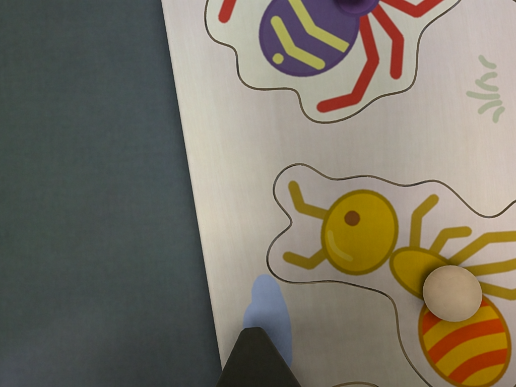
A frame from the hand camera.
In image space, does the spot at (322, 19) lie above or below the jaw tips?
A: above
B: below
A
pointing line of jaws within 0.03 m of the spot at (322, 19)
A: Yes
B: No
B
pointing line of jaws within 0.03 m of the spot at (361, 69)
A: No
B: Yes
A
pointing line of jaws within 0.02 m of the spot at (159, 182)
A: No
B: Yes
A
